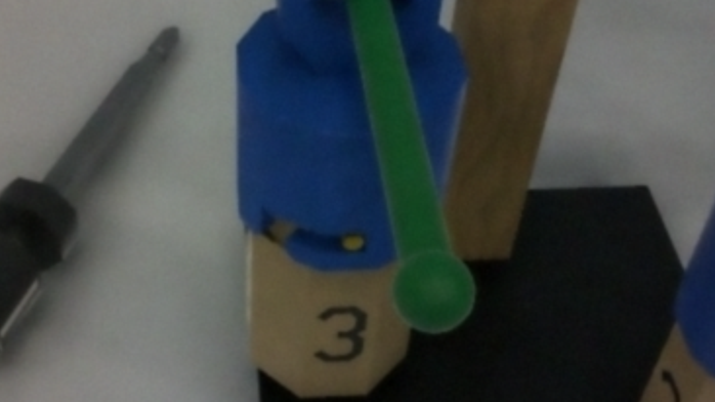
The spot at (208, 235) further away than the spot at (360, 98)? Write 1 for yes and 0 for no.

1

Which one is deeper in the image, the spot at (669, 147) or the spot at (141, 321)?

the spot at (669, 147)

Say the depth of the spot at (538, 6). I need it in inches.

The camera is 10.7 in from the spot at (538, 6).

